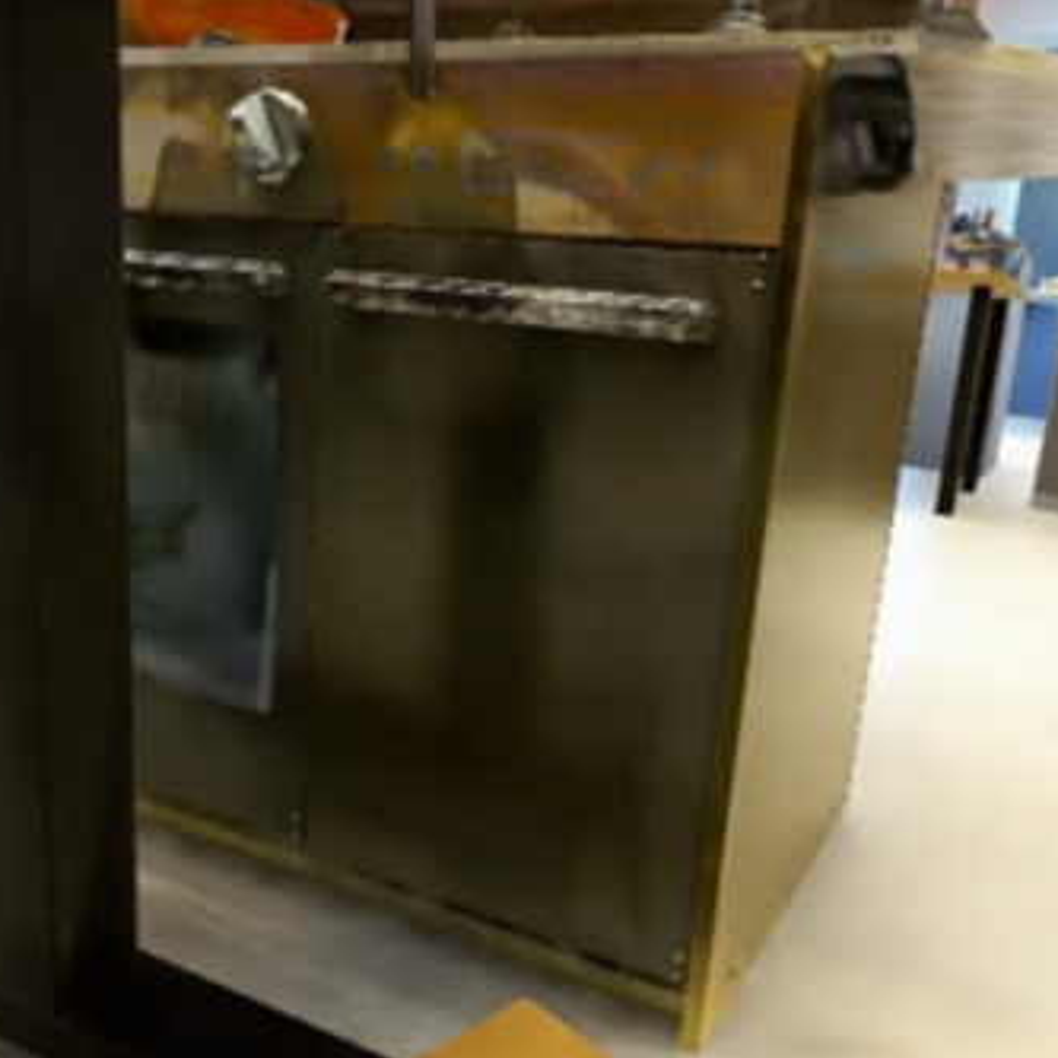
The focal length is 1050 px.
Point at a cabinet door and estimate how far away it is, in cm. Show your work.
Pixel: (608, 554)
Edge pixels: (507, 921), (548, 241)
Size in pixels = √((548 - 507)² + (921 - 241)²) = 681 px
True size ≈ 42.4 cm
Distance from the camera = focal length × true size / size in pixels = 1050 × 42.4 / 681 = 65.4 cm
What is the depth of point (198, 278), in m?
0.65
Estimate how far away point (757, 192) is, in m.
0.53
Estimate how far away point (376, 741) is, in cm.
70.4
